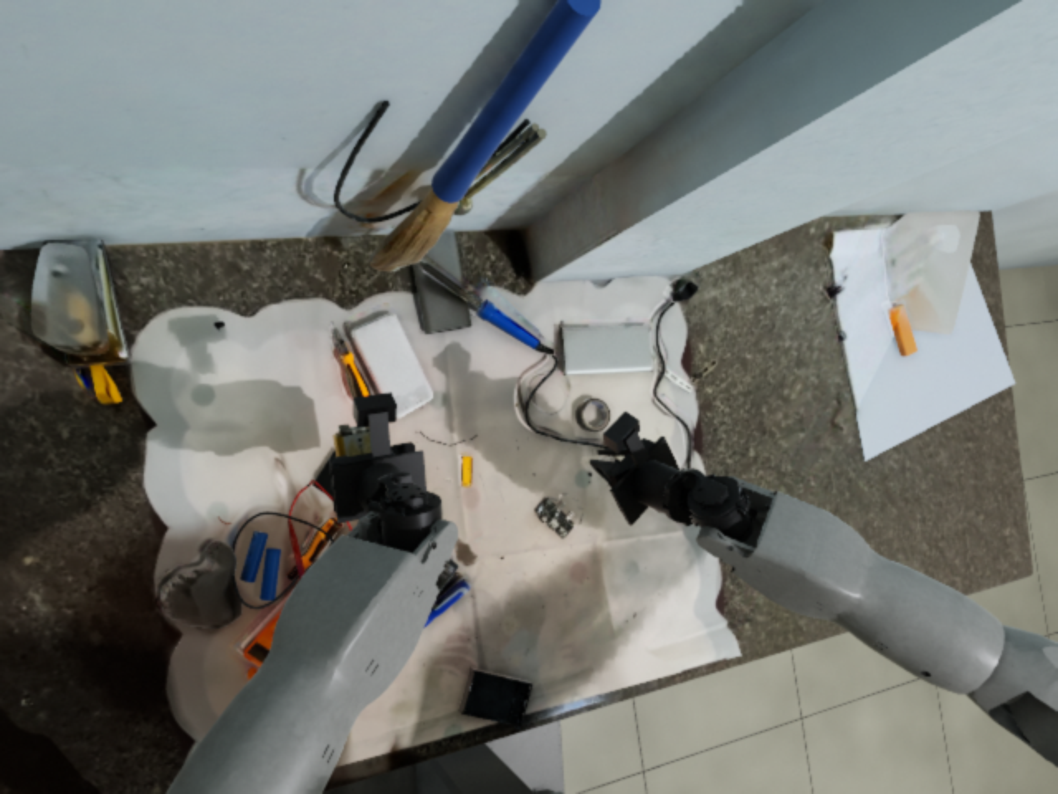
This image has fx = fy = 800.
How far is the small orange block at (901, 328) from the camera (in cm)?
144.3
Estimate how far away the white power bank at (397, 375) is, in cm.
108.6
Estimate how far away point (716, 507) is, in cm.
89.7
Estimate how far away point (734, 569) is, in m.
0.912
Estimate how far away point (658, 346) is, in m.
1.243
